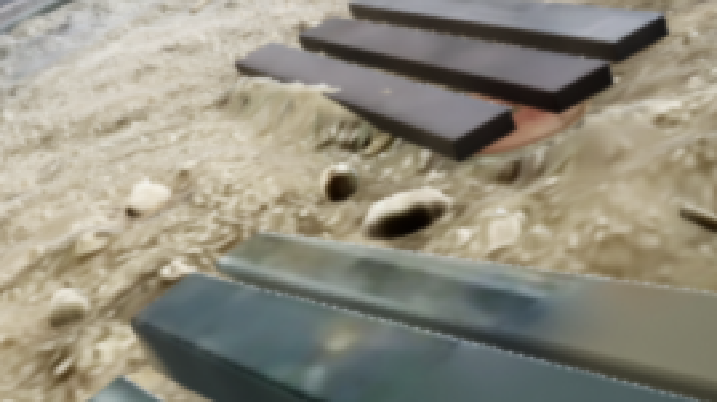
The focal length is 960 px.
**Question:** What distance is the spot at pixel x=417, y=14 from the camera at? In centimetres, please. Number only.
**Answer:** 47.8

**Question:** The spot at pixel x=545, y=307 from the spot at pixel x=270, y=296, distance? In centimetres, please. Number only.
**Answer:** 7.6

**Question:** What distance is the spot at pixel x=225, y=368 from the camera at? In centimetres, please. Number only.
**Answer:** 23.8

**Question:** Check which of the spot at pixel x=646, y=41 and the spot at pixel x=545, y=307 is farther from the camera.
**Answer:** spot at pixel x=646, y=41

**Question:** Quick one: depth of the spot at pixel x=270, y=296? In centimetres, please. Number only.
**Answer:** 26.0

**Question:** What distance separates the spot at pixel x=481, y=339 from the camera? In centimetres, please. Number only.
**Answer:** 22.2

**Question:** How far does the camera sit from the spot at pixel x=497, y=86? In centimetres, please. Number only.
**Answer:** 36.5

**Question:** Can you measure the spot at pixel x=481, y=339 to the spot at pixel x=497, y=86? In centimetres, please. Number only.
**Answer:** 16.2

